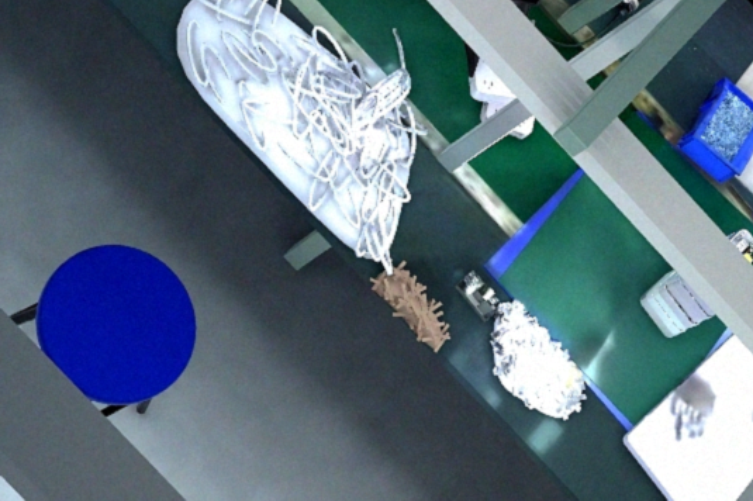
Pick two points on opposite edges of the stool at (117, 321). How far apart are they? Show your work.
Physical span ≈ 27.8 cm
Endpoints: (61, 263), (175, 381)
Span in pixels = √((175 - 61)² + (381 - 263)²) = 164 px
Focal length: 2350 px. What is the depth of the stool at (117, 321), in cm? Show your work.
Depth = focal length · physical span / span in pixels = 2350 · 27.8 / 164 = 398.4 cm
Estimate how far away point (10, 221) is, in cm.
446.6
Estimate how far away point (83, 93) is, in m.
4.612
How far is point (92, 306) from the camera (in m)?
4.020
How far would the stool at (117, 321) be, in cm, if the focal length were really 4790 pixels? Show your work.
Depth = focal length · physical span / span in pixels = 4790 · 27.8 / 164 = 812.0 cm
